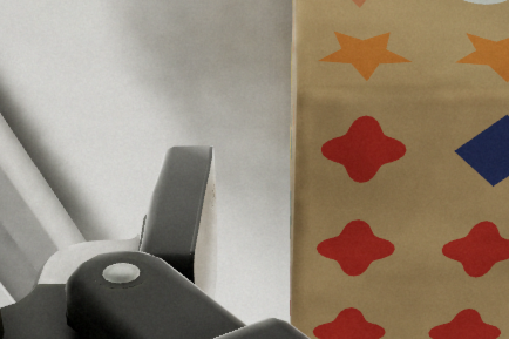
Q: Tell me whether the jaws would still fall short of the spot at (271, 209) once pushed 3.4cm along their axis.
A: Yep.
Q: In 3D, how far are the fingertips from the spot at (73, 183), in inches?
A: Roughly 3.7in.
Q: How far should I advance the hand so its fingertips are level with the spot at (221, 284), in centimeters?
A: That'd be 6.2cm.
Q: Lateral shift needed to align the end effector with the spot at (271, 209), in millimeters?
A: Roughly 30mm to the left.
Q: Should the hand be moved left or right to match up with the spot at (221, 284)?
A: I'd say left.
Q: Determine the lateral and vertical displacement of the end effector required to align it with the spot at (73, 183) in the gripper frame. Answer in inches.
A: Move the gripper 2.9in to the left and 1.0in down.
